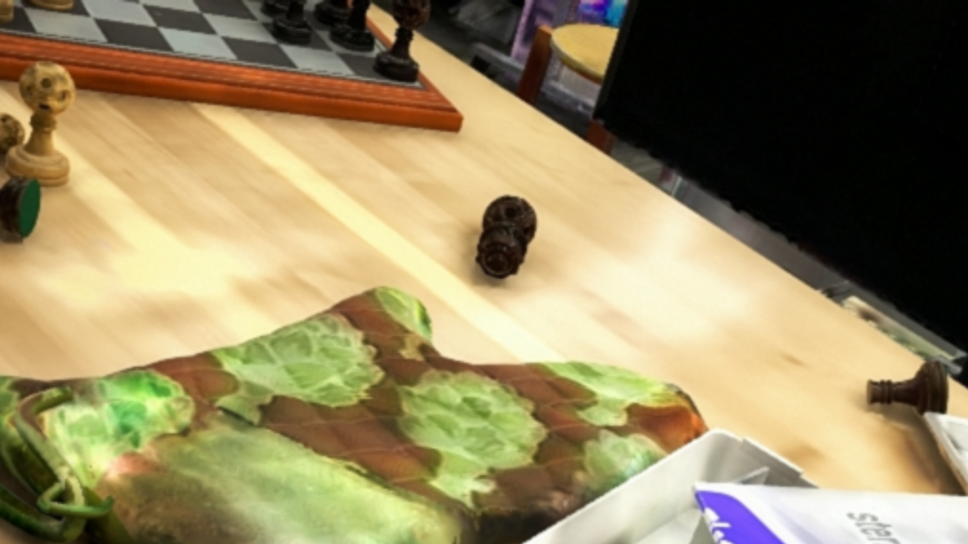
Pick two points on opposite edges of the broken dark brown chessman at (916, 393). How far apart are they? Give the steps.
True span ≈ 3.8 cm
Edge pixels: (883, 404), (948, 383)
Span in the image = √((948 − 883)² + (404 − 383)²) = 68 px
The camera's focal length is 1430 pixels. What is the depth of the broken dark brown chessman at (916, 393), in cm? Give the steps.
Depth = focal length × true span ÷ span in the image = 1430 × 3.8 ÷ 68 = 79.9 cm
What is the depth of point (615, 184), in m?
0.977
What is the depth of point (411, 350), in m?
0.634
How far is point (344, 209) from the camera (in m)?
0.804
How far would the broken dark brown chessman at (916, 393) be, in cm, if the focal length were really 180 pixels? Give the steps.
Depth = focal length × true span ÷ span in the image = 180 × 3.8 ÷ 68 = 10.1 cm
